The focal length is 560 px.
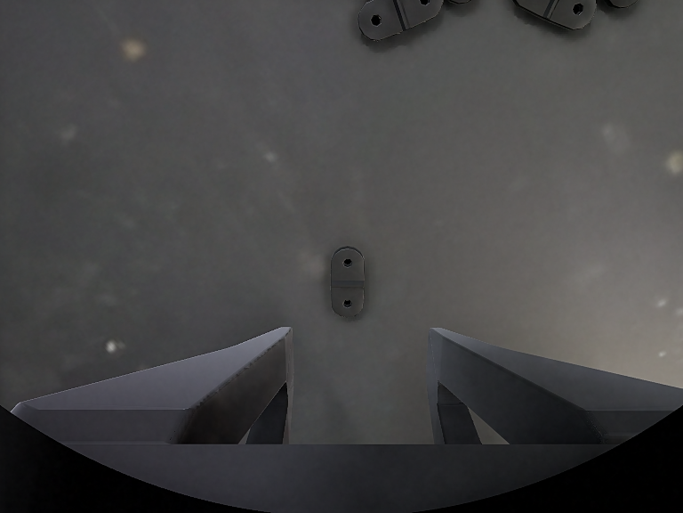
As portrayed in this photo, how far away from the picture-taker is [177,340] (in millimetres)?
178

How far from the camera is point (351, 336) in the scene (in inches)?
7.00

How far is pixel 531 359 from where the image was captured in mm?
83

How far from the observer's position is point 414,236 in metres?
0.167

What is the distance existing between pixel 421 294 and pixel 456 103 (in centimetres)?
5.7

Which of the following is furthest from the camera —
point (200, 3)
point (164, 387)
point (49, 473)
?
point (200, 3)

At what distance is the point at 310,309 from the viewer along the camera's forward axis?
175mm

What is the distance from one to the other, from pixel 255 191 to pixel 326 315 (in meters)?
0.044

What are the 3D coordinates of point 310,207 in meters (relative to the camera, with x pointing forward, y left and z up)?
(0.163, 0.009, 0.014)

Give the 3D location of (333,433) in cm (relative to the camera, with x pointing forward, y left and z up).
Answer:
(19.0, 0.3, -6.0)

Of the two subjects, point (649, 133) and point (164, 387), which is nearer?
point (164, 387)

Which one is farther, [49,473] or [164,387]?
[164,387]

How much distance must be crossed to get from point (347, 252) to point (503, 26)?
0.074 metres

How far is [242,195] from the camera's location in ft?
0.532

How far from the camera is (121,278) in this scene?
17.1 cm

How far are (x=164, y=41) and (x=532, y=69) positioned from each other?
0.099 metres

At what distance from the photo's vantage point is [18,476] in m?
0.016

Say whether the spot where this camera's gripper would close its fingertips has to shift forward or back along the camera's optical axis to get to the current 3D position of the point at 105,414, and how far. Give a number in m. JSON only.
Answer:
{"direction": "back", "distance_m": 0.077}

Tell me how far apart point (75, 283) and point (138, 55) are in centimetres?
7.1

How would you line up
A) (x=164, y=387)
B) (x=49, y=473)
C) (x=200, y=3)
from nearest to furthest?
(x=49, y=473) → (x=164, y=387) → (x=200, y=3)

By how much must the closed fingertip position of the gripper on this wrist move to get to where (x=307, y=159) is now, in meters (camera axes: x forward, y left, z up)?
(0.029, 0.014, 0.050)

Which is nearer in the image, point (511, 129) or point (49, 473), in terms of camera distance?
point (49, 473)

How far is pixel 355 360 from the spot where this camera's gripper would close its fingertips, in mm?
52

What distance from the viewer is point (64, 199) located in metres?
0.162

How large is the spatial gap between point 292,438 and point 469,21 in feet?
0.461

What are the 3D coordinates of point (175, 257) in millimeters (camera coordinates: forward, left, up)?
(169, 50, 0)

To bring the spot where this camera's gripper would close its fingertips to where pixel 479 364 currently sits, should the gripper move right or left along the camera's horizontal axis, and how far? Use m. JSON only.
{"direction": "right", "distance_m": 0.017}
